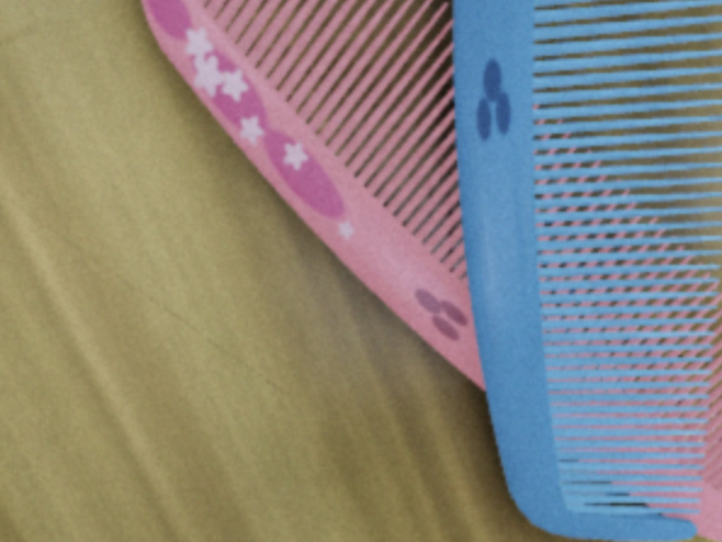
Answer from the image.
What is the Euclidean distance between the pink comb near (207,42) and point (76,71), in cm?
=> 3.0 cm.
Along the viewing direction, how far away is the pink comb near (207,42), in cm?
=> 12.5 cm.
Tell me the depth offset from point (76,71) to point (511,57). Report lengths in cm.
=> -2.1 cm.
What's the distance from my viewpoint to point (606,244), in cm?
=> 11.6 cm.
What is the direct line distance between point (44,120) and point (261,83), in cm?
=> 4.9 cm.
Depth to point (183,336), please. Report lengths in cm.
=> 14.0 cm.
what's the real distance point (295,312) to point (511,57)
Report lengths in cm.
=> 7.2 cm.
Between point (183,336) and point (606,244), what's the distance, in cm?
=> 9.8 cm.
